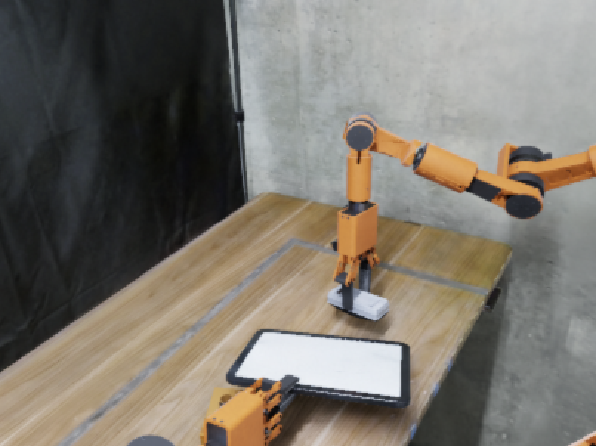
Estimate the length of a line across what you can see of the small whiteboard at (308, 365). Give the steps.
Actual span ~ 27.8 cm
Opposite edges: (236, 358), (409, 375)
Span in the image = sqrt((409 - 236)**2 + (375 - 358)**2) = 174 px
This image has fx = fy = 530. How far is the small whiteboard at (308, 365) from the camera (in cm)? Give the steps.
Depth = focal length * actual span / span in the image = 530 * 27.8 / 174 = 84.7 cm
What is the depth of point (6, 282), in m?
1.054
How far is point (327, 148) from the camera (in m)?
1.487
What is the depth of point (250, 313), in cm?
115.0
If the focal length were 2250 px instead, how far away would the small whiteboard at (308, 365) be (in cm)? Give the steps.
Depth = focal length * actual span / span in the image = 2250 * 27.8 / 174 = 359.5 cm
